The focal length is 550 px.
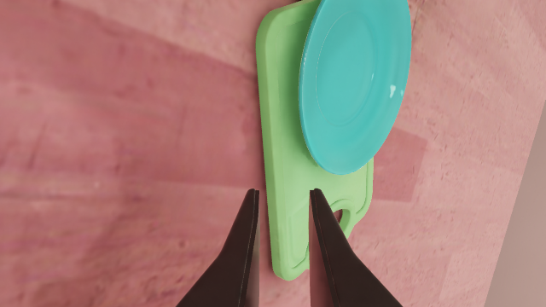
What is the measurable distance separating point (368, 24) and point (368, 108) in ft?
0.14

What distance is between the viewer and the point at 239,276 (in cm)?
10.7

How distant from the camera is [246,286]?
10.5 cm

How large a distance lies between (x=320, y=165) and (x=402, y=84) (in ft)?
0.27

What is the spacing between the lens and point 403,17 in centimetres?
27.9

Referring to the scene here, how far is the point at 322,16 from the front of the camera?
23.1 centimetres

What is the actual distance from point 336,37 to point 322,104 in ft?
0.10

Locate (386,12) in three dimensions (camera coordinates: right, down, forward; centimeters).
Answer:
(5.6, -7.0, 27.2)

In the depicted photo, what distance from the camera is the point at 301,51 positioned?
9.14 inches

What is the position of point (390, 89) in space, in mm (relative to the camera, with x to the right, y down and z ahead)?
(62, -34, 292)

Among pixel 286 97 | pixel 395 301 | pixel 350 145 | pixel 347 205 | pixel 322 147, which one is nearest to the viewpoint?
pixel 395 301

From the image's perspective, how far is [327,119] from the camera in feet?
0.84

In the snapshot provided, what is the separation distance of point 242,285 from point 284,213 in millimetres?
145

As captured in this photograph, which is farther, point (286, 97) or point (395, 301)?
point (286, 97)

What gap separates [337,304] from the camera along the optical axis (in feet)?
0.33

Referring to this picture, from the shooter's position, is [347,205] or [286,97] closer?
[286,97]

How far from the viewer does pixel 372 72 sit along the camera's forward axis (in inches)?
11.01
